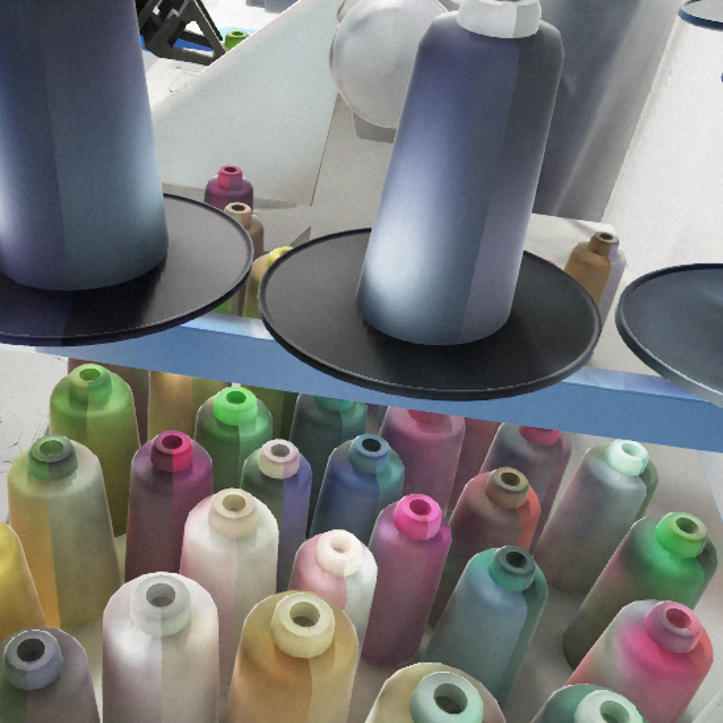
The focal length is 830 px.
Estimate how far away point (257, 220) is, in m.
0.759
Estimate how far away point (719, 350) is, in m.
0.327
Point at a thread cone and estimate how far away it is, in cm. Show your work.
Position in the image: (508, 91)
Endpoints: (423, 343), (504, 1)
Apparent size = √((504 − 423)² + (343 − 1)²) = 351 px
Physical size ≈ 11.6 cm
Depth = focal length × physical size ÷ apparent size = 830 × 11.6 ÷ 351 = 27.4 cm
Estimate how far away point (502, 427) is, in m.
0.556
